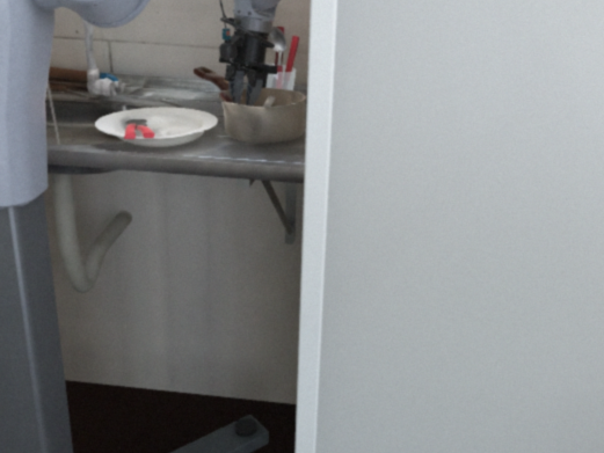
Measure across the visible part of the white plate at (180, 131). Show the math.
Actual span ≈ 21.1 cm
Edge pixels: (96, 127), (210, 127)
Span in pixels = 210 - 96 = 114 px
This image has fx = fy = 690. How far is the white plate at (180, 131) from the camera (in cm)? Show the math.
Distance = focal length * actual span / span in pixels = 690 * 21.1 / 114 = 127.7 cm
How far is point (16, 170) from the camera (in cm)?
107.5
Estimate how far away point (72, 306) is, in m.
1.988
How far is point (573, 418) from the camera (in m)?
1.105
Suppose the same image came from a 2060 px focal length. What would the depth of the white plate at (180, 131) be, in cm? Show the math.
Distance = focal length * actual span / span in pixels = 2060 * 21.1 / 114 = 381.3 cm
